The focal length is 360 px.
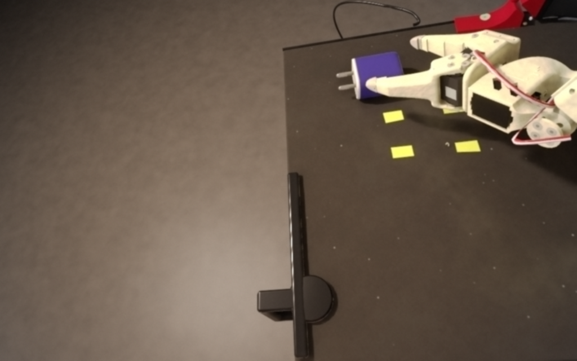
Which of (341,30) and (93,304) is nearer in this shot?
(93,304)

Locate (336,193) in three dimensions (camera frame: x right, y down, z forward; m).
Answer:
(0.047, 0.013, 0.356)

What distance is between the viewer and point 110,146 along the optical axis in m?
1.412

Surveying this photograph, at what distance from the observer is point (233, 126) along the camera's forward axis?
135.3 cm

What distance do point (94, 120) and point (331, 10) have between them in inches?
43.14

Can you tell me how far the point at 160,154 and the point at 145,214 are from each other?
241mm

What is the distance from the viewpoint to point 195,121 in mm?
1397

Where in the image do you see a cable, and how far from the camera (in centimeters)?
(405, 10), 44.8 centimeters

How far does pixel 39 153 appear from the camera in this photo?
146.2cm

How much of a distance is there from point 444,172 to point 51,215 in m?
1.397

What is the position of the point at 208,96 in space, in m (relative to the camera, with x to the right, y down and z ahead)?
(-0.320, -0.336, 1.447)

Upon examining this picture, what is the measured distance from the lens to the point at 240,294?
106.2 centimetres

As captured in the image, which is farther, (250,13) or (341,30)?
(250,13)

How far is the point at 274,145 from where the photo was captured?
128.2cm

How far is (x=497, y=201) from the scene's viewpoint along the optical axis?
326 millimetres

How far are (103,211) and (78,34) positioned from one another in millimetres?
1046

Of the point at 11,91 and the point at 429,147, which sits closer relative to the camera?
the point at 429,147

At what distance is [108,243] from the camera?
1.215m
